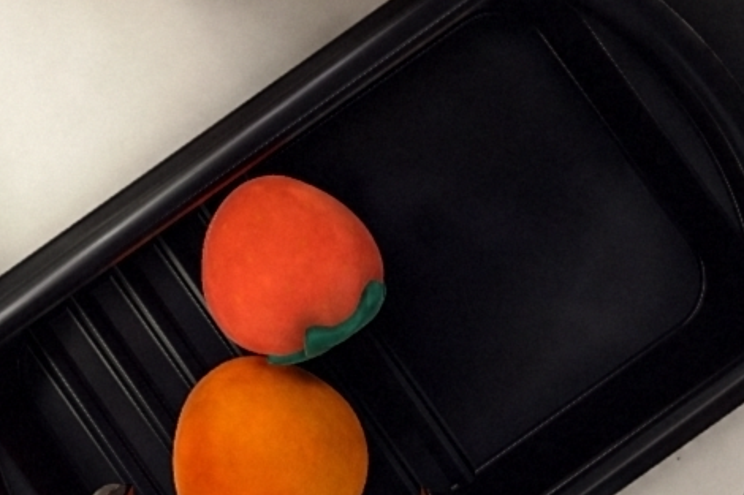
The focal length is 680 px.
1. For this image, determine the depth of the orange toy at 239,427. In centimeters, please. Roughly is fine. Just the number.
18
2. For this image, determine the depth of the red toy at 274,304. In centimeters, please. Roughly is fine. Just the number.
17
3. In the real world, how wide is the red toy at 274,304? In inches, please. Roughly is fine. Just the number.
2
